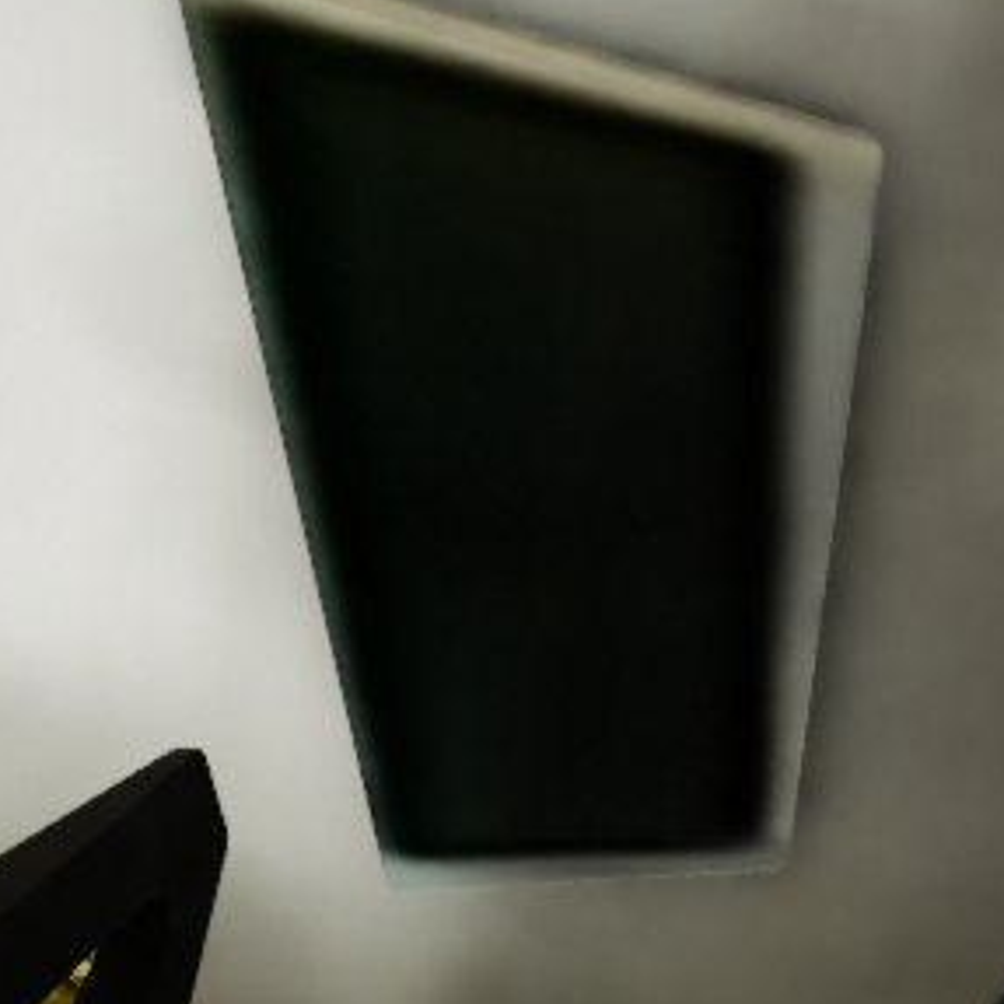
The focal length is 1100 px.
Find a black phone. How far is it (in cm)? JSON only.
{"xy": [610, 239], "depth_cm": 14.0}
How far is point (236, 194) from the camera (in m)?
0.138
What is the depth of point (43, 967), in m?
0.085
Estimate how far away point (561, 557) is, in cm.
16.5
